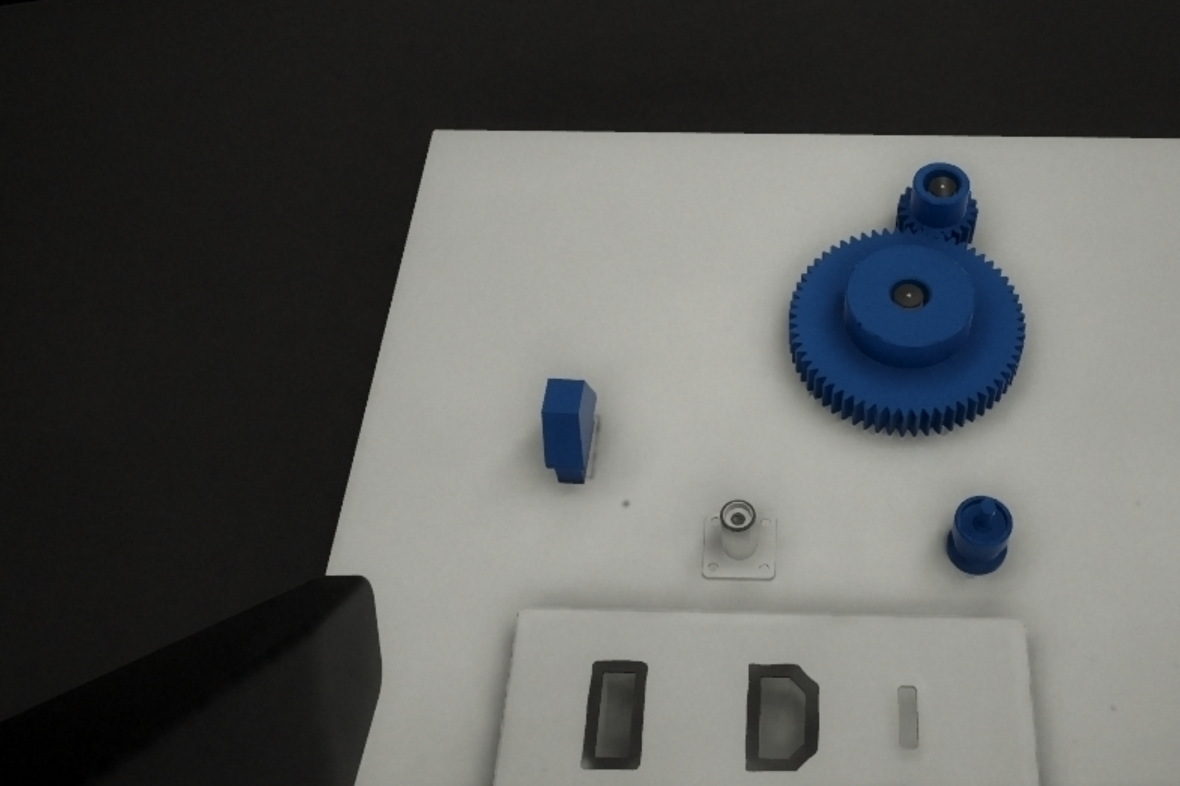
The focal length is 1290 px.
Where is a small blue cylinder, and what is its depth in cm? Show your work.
Location: (973, 550)
Edges: (951, 526), (1008, 544)
Size in the image = √((1008 − 951)² + (544 − 526)²) = 60 px
Physical size ≈ 1.4 cm
Distance from the camera = focal length × physical size ÷ size in the image = 1290 × 1.4 ÷ 60 = 30.1 cm
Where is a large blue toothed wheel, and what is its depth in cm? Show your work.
Location: (862, 332)
Edges: (789, 312), (1021, 351)
Size in the image = √((1021 − 789)² + (351 − 312)²) = 235 px
Physical size ≈ 6.2 cm
Distance from the camera = focal length × physical size ÷ size in the image = 1290 × 6.2 ÷ 235 = 34.0 cm
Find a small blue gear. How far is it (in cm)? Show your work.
Location: (922, 209)
Edges: (905, 193), (978, 211)
Size in the image = √((978 − 905)² + (211 − 193)²) = 75 px
Physical size ≈ 2.1 cm
Distance from the camera = focal length × physical size ÷ size in the image = 1290 × 2.1 ÷ 75 = 36.1 cm
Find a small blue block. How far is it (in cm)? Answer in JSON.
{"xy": [577, 429], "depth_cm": 31.1}
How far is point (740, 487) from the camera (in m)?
0.327
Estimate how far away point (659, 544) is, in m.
0.318
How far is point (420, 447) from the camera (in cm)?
33.5
